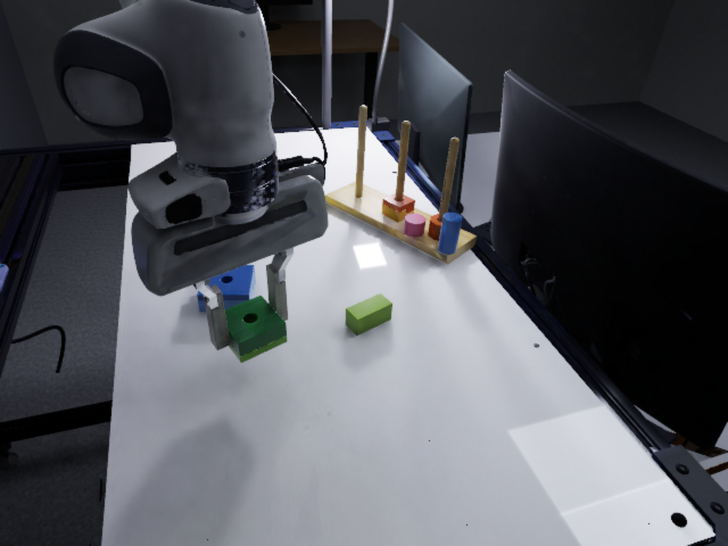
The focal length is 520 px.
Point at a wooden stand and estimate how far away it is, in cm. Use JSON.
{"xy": [348, 203], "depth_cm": 94.4}
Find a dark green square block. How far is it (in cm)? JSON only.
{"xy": [256, 331], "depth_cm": 58.0}
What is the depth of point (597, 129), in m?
0.756
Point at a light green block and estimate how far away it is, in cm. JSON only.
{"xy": [375, 312], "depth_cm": 69.2}
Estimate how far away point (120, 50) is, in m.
0.396
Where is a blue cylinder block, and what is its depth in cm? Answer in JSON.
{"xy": [455, 218], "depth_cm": 79.7}
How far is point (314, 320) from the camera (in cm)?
71.6
